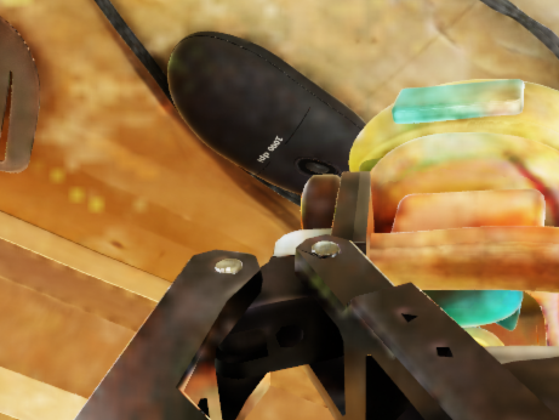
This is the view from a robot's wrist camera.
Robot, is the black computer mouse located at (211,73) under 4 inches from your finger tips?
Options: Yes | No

No

